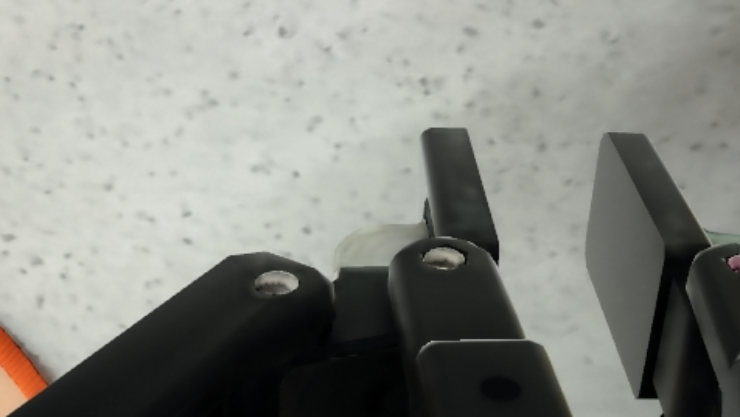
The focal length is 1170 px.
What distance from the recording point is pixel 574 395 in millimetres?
280

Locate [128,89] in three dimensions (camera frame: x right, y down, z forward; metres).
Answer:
(-0.050, -0.024, 0.238)

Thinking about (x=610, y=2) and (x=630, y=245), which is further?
(x=610, y=2)

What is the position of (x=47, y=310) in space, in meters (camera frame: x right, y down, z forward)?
(-0.073, 0.023, 0.262)

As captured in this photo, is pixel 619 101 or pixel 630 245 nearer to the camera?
pixel 630 245

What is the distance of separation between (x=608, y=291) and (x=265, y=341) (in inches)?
2.58

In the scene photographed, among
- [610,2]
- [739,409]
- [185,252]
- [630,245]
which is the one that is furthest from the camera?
[185,252]

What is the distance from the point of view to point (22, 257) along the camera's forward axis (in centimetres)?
25.6

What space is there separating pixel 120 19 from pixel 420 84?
0.204 ft

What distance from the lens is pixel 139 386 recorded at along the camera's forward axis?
10.5 cm

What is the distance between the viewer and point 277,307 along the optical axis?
0.118m

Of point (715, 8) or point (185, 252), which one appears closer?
point (715, 8)

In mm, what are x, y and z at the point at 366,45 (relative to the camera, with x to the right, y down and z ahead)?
(-1, -33, 236)

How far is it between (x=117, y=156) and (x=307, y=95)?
0.042m

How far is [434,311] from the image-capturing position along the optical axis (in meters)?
0.118

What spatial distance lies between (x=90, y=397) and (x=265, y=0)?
5.53 inches

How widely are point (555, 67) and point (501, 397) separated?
0.151 meters

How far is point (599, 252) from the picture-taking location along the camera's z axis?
0.557 ft

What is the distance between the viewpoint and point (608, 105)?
245 millimetres

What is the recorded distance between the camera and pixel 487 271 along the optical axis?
4.94 inches

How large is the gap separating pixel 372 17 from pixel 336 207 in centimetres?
4.3

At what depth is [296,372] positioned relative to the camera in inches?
4.73

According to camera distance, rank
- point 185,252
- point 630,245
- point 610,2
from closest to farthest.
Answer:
1. point 630,245
2. point 610,2
3. point 185,252
